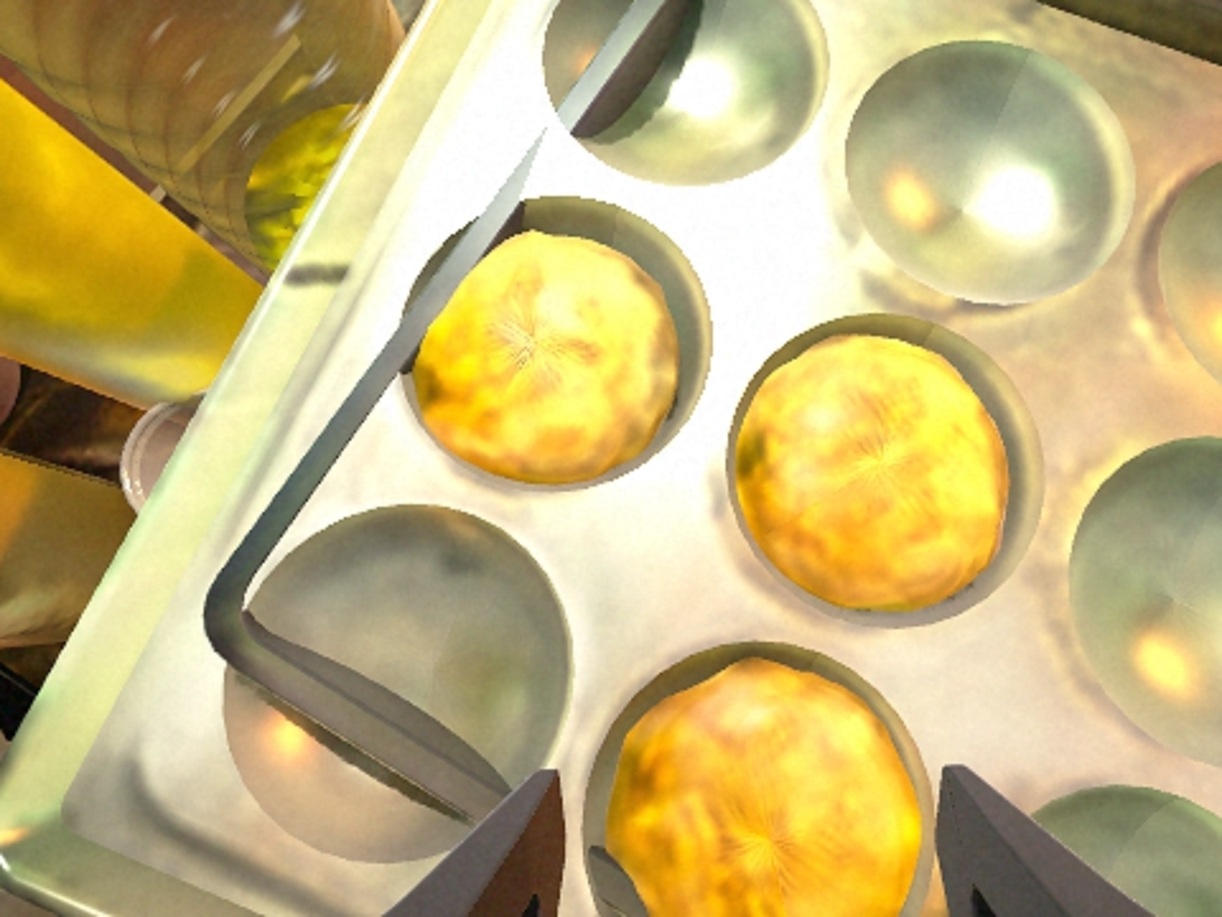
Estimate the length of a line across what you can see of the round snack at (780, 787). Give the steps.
True size ≈ 5.6 cm
Edges: (614, 787), (911, 787)
Size in pixels = 911 - 614 = 297 px
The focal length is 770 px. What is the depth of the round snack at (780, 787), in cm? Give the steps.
Depth = focal length * true size / size in pixels = 770 * 5.6 / 297 = 14.5 cm
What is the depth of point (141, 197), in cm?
21.5
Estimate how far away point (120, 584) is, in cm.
13.6
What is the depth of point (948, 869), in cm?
10.0
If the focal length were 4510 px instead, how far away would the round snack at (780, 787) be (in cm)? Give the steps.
Depth = focal length * true size / size in pixels = 4510 * 5.6 / 297 = 85.0 cm
